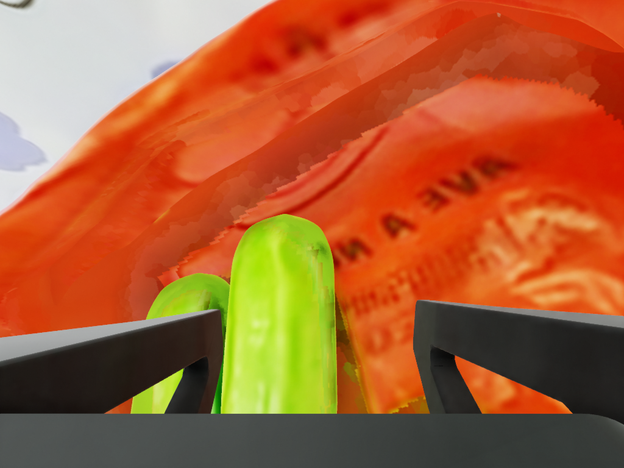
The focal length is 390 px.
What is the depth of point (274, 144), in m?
0.19
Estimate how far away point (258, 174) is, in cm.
20.1
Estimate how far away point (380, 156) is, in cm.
19.3
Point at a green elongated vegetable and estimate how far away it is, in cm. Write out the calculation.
Location: (284, 301)
Edges: (227, 313), (335, 313)
Size in the image = 335 - 227 = 108 px
True size: about 4.2 cm
Distance = focal length * true size / size in the image = 390 * 4.2 / 108 = 15.2 cm
